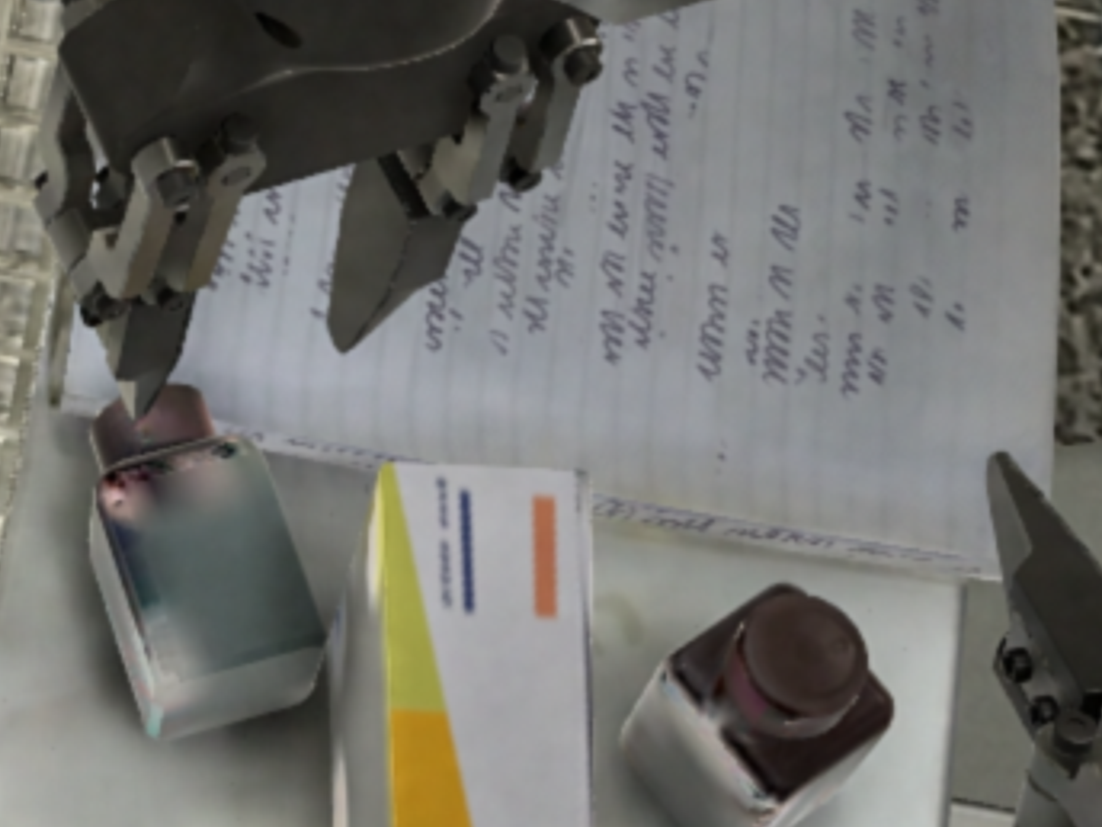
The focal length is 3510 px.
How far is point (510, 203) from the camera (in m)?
0.81
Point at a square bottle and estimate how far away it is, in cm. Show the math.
Position in the image: (180, 568)
Endpoints: (160, 449), (247, 717)
Size in pixels = √((247 - 160)² + (717 - 449)²) = 282 px
Physical size ≈ 6.3 cm
Depth = focal length · physical size / size in pixels = 3510 · 6.3 / 282 = 78.4 cm
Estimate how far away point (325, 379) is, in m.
0.80
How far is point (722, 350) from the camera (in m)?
0.80
